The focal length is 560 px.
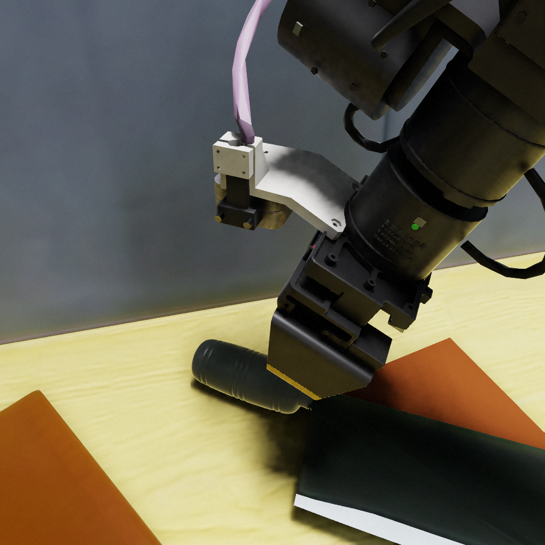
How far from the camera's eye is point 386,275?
0.928ft

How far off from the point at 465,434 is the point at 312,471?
0.364 feet

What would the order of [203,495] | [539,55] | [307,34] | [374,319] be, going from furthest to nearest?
[374,319], [203,495], [307,34], [539,55]

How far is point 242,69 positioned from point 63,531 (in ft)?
0.969

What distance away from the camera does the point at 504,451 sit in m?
0.378

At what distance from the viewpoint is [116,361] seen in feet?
1.545

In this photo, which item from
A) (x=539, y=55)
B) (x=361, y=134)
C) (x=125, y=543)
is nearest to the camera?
(x=539, y=55)

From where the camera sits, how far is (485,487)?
1.176 ft

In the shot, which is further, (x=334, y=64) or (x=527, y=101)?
(x=334, y=64)

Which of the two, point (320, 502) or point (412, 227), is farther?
point (320, 502)

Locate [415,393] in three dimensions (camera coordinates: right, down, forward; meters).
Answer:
(0.108, 0.092, 0.424)

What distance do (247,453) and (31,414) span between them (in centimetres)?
16.6

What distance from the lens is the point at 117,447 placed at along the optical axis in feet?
1.350

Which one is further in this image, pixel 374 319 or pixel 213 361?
pixel 374 319

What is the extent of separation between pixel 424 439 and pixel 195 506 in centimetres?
16.3

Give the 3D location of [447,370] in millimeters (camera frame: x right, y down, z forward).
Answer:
(138, 77, 440)

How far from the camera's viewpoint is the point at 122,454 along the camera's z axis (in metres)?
0.407

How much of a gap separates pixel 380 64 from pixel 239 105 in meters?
0.072

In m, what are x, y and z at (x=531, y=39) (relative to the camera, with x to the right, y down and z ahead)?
(0.082, -0.074, 0.177)

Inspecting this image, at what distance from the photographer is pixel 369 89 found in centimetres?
24.3

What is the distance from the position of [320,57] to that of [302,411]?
27.1cm

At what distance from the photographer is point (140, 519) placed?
35.6cm

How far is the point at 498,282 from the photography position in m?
0.528
